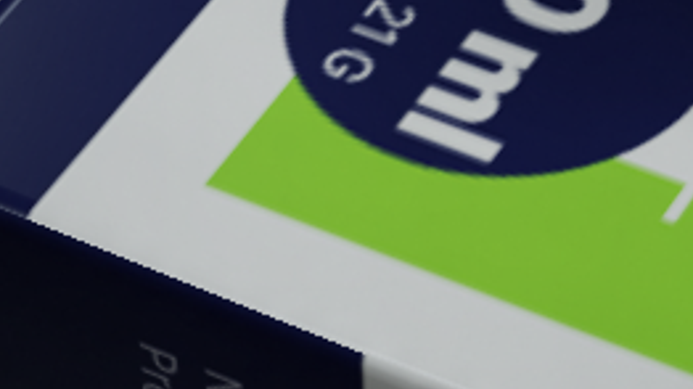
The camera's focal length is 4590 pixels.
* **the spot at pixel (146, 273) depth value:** 49 cm
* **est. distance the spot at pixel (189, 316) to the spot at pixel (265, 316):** 1 cm
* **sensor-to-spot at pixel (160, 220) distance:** 49 cm
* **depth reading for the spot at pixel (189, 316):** 49 cm
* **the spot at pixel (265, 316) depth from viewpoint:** 48 cm
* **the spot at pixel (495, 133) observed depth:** 50 cm
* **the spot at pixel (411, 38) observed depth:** 51 cm
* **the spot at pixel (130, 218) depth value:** 49 cm
